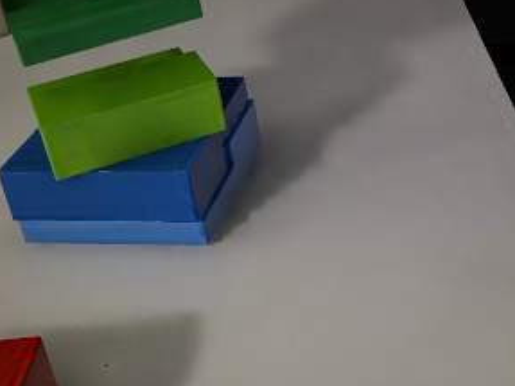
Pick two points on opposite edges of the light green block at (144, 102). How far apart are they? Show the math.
Physical size ≈ 5.9 cm
Endpoints: (41, 134), (216, 81)
Size in the image = √((216 - 41)² + (134 - 81)²) = 183 px
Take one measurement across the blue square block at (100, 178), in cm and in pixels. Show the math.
Physical size ≈ 7.6 cm
Endpoints: (8, 204), (222, 145)
Size in the image = √((222 - 8)² + (204 - 145)²) = 222 px
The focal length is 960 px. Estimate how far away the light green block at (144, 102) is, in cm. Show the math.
Depth = focal length × physical size / size in the image = 960 × 5.9 / 183 = 31.0 cm
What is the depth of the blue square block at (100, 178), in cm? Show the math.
Depth = focal length × physical size / size in the image = 960 × 7.6 / 222 = 32.9 cm
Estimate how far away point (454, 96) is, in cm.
41.0
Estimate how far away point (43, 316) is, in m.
0.306
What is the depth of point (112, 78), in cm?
36.3
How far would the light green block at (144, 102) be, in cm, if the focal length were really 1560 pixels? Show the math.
Depth = focal length × physical size / size in the image = 1560 × 5.9 / 183 = 50.3 cm
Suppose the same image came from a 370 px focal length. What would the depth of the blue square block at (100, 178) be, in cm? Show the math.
Depth = focal length × physical size / size in the image = 370 × 7.6 / 222 = 12.7 cm
